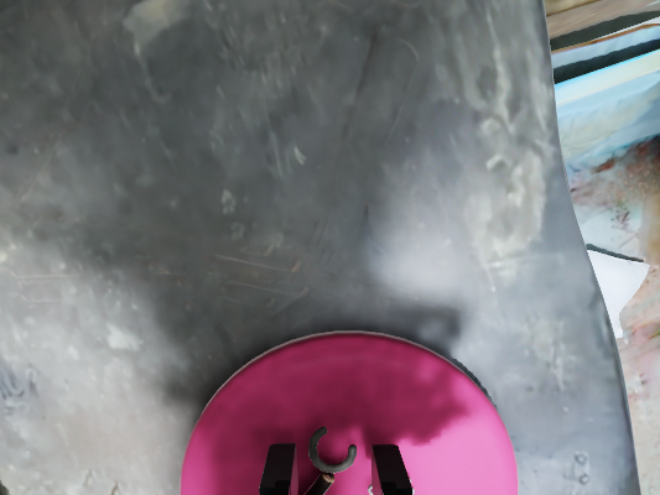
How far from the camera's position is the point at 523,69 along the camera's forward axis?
11.7 cm

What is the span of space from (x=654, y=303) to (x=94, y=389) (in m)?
0.305

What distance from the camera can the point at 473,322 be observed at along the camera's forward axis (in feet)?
0.426

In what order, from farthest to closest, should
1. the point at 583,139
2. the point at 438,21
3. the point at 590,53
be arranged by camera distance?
1. the point at 583,139
2. the point at 590,53
3. the point at 438,21

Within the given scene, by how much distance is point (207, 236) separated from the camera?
0.122 metres

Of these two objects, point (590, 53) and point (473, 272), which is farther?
point (590, 53)

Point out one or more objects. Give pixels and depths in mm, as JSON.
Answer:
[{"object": "short dark rod", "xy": [327, 479], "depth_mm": 121}]

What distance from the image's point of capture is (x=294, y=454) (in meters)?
0.107

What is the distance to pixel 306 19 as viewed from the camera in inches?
4.44

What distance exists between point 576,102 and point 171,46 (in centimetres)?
19.0

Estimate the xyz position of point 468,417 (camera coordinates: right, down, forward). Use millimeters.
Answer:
(48, 59, 125)

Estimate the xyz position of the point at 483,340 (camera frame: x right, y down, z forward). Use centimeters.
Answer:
(5.5, 3.4, 13.1)

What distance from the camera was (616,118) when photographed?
193 millimetres

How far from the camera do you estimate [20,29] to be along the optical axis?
11.1 centimetres

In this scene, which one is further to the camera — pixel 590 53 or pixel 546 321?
pixel 590 53

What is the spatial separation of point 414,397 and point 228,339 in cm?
6.8

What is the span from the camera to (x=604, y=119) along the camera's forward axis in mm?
194

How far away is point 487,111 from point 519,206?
0.033 meters
